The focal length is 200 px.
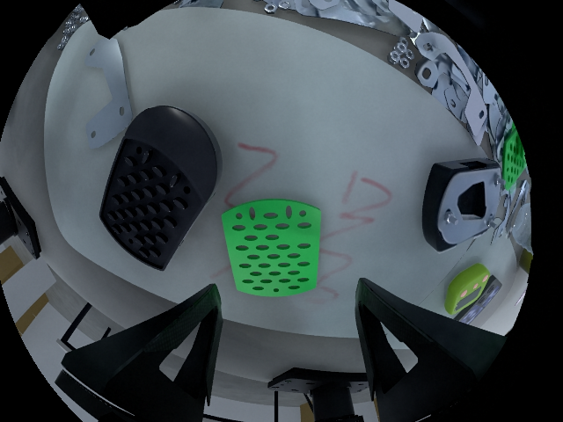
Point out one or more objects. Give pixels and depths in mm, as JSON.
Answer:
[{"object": "silver metal plate", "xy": [472, 119], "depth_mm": 87}, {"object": "green digital timer", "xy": [478, 273], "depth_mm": 135}]

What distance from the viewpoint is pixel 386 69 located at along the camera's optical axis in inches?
3.37

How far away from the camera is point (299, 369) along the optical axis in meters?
0.216

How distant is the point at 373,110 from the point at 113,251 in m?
0.234

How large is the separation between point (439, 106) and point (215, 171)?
0.486 ft

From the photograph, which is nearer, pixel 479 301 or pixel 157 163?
pixel 157 163

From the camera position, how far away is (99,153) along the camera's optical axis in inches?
4.05

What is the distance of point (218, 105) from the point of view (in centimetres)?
9.7

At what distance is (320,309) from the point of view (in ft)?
0.528

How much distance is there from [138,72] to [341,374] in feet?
1.385

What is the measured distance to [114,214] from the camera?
103 mm

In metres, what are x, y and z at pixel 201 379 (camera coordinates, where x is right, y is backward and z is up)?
(-0.035, -0.061, -0.074)

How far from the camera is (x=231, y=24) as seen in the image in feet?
0.248

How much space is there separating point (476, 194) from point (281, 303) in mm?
192

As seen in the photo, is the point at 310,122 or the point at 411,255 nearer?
the point at 310,122

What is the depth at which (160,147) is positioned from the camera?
8.7 centimetres

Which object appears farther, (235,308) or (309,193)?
(235,308)

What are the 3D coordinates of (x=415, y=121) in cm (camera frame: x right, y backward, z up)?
(8.6, -9.9, 5.7)
